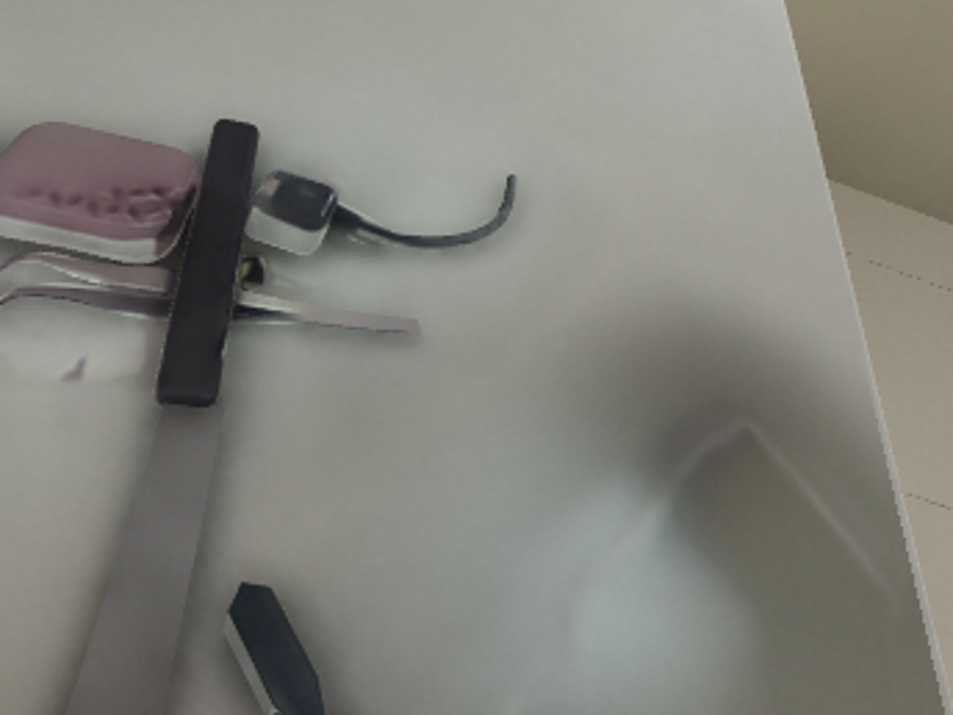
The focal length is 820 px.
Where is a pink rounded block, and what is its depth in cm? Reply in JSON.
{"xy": [128, 184], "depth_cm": 24.4}
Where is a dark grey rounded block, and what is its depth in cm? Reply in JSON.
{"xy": [300, 223], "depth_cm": 24.7}
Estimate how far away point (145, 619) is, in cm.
16.6
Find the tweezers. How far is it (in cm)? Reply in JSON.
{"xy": [84, 270], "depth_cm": 21.9}
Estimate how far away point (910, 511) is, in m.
1.263
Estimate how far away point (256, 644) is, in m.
0.161
